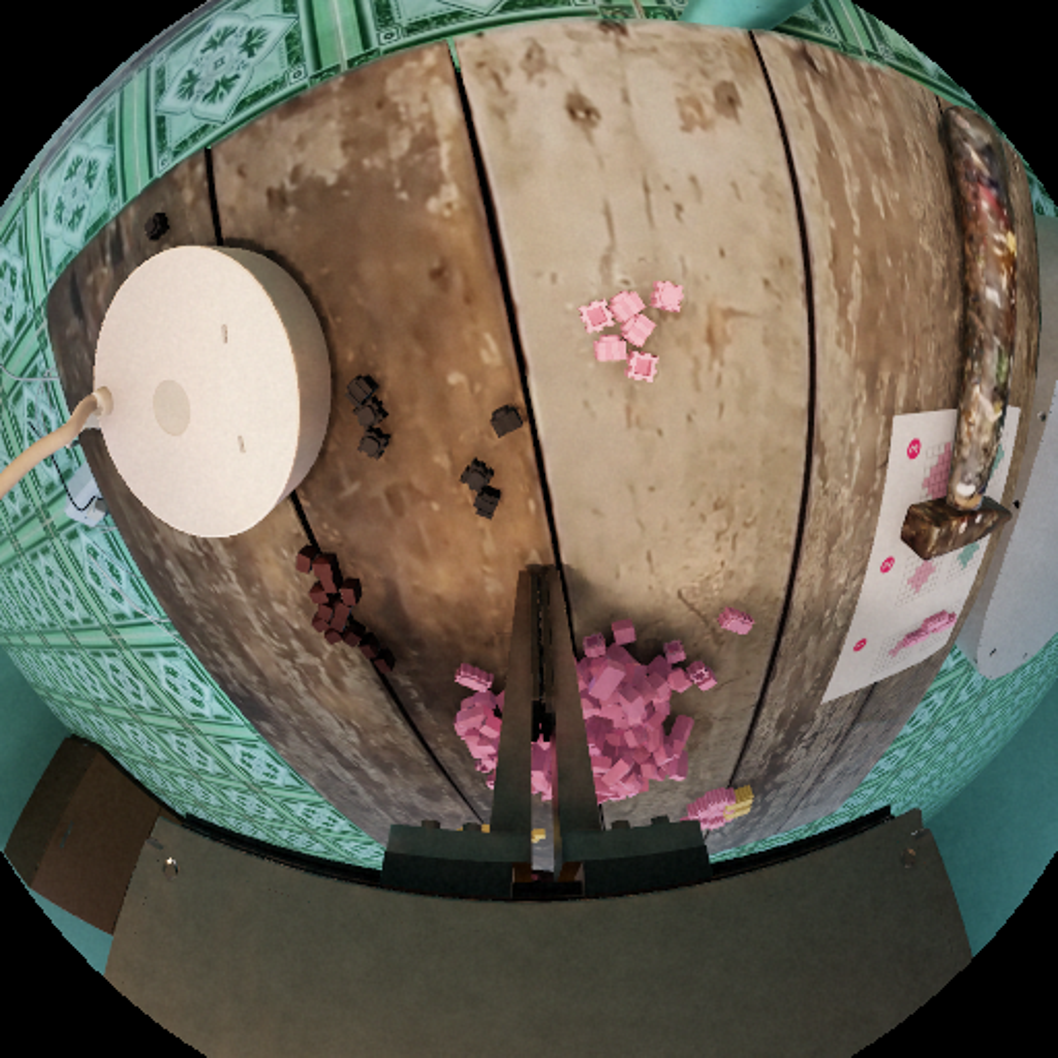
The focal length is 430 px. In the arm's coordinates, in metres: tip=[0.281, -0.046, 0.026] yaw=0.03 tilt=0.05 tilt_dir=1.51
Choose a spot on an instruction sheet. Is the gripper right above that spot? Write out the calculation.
Instruction sheet: pixel (891, 569)
Spot straight below the gripper: (537, 584)
Offset right in the image ≈ 0.172 m
Offset up in the image ≈ 0.003 m
Image right, in the arm's axes = (cos(yaw), sin(yaw)) = (cos(0.03), sin(0.03)) = (1.000, 0.030)
Image up, in the arm's axes = (-sin(yaw), cos(yaw)) = (-0.030, 1.000)
Move = offset right * image right + offset up * image up = 0.172 * (1.000, 0.030) + 0.003 * (-0.030, 1.000) = (0.172, 0.008) m
Goal = tip + move = (0.281, -0.046) + (0.172, 0.008) = (0.453, -0.038) m
Length of the move = sqrt(0.172^2 + 0.008^2) = 0.172 m
Lined up (within 0.02 m)? 0.172 >= 0.02, so no
